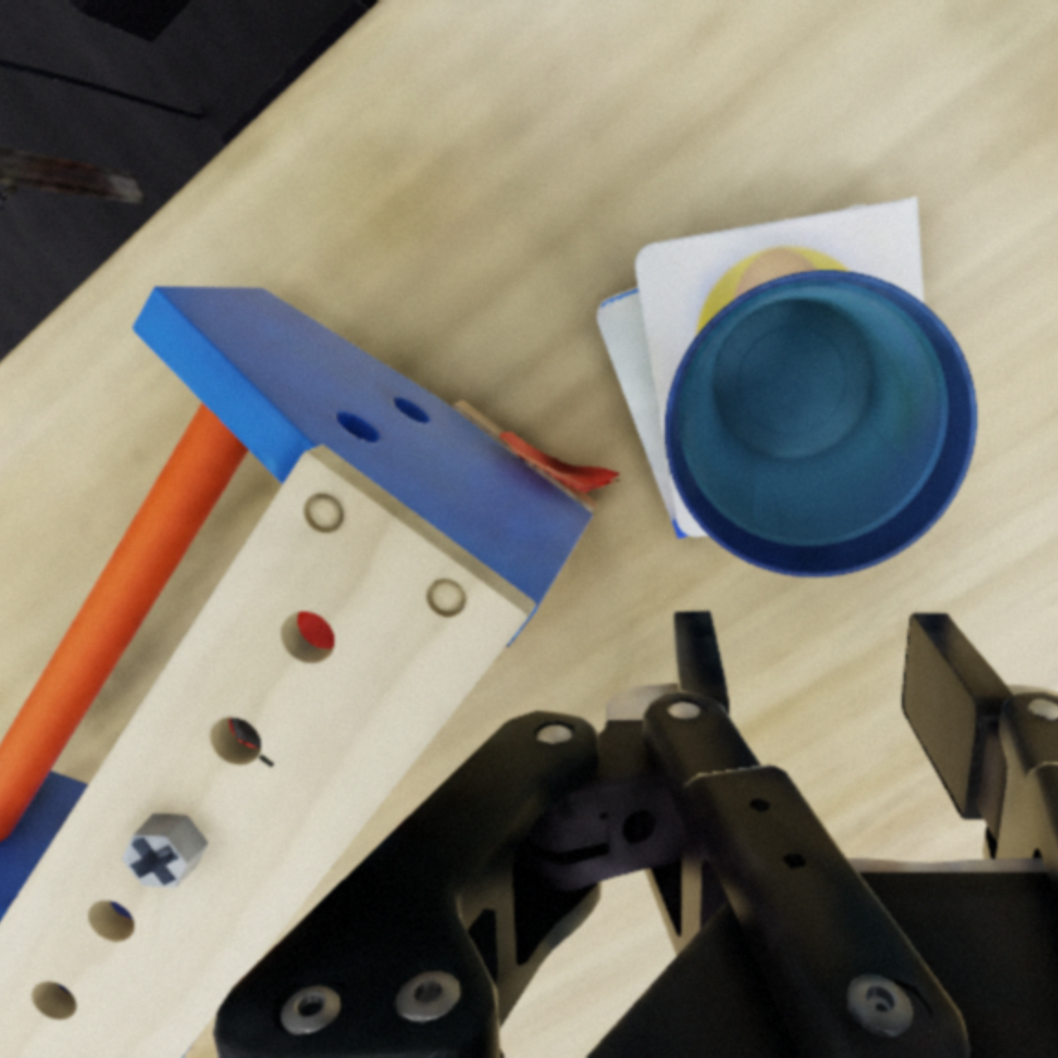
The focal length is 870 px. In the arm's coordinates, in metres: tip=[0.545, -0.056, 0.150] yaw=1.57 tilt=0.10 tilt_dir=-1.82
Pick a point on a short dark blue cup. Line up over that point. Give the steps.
Short dark blue cup: at (864, 412)
Spot straight below the gripper: (789, 566)
Offset right in the image: about 0.028 m
Offset up in the image: about 0.029 m
Image right, in the arm's axes = (cos(yaw), sin(yaw)) = (cos(1.57), sin(1.57)) = (0.001, 1.000)
Image up, in the arm's axes = (-sin(yaw), cos(yaw)) = (-1.000, 0.001)
Move = offset right * image right + offset up * image up = 0.028 * (0.001, 1.000) + 0.029 * (-1.000, 0.001) = (-0.029, 0.028) m
Goal = tip + move = (0.545, -0.056) + (-0.029, 0.028) = (0.516, -0.028) m
Length of the move = sqrt((-0.029)^2 + 0.028^2) = 0.040 m
Lined up before moving (within 0.02 m)? 0.040 >= 0.02, so no
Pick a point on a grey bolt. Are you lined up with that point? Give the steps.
Grey bolt: at (153, 860)
Spot straight below the gripper: (789, 566)
Offset right in the image: about -0.179 m
Offset up in the image: about -0.091 m
Image right, in the arm's axes = (cos(yaw), sin(yaw)) = (cos(1.57), sin(1.57)) = (0.001, 1.000)
Image up, in the arm's axes = (-sin(yaw), cos(yaw)) = (-1.000, 0.001)
Move = offset right * image right + offset up * image up = -0.179 * (0.001, 1.000) + (-0.091) * (-1.000, 0.001) = (0.091, -0.179) m
Goal = tip + move = (0.545, -0.056) + (0.091, -0.179) = (0.636, -0.235) m
Length of the move = sqrt(0.091^2 + (-0.179)^2) = 0.201 m
Lined up (within 0.02 m)? 0.201 >= 0.02, so no
